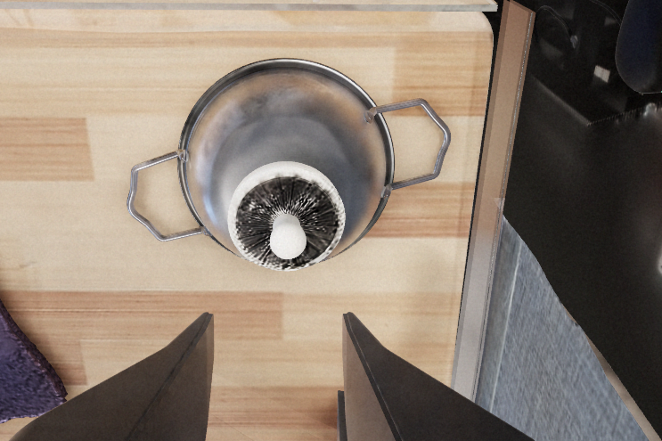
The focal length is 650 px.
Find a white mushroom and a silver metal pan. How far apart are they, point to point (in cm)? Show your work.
White mushroom: at (309, 222), depth ≈ 24.7 cm
Silver metal pan: at (240, 139), depth ≈ 26.0 cm
Gap in the image plane ≈ 4.3 cm
Depth gap = 26.0 − 24.7 = 1.3 cm
Total distance = √(gap in the image plane² + depth gap²) = √(4.3² + 1.3²) = 4.5 cm
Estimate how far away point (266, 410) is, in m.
0.356
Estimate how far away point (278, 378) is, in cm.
34.7
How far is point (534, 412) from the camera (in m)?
0.287
